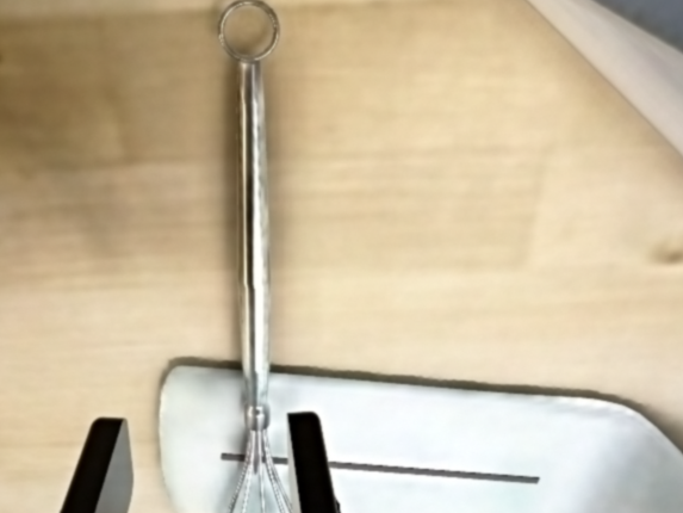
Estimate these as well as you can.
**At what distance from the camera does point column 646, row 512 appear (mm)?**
217 millimetres

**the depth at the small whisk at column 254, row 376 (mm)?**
176 millimetres

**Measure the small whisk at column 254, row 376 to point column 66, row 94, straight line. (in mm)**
83 millimetres

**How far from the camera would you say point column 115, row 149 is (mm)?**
148 millimetres

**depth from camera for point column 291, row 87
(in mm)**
145 millimetres

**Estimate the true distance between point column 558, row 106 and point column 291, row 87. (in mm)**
58 millimetres

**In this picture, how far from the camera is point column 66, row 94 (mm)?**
140 millimetres

